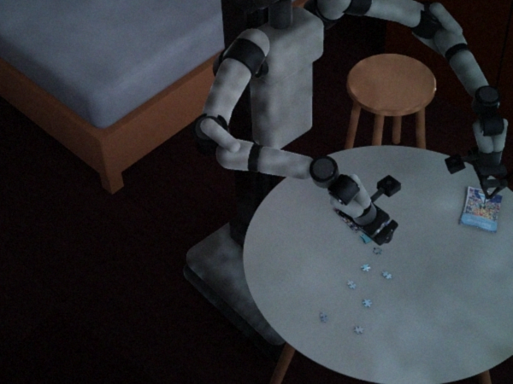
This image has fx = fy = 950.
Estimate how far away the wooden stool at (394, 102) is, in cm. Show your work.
Real size ≈ 25.0 cm
Edge pixels: (353, 101), (427, 104)
Apparent size = √((427 - 353)² + (104 - 101)²) = 74 px
Distance = focal length · real size / apparent size = 950 · 25.0 / 74 = 320.9 cm
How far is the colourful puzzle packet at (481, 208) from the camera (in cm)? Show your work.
Real size ≈ 8.8 cm
Edge pixels: (465, 205), (498, 213)
Apparent size = √((498 - 465)² + (213 - 205)²) = 34 px
Distance = focal length · real size / apparent size = 950 · 8.8 / 34 = 245.9 cm
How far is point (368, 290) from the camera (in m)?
2.42
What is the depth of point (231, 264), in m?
3.16
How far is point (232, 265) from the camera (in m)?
3.15
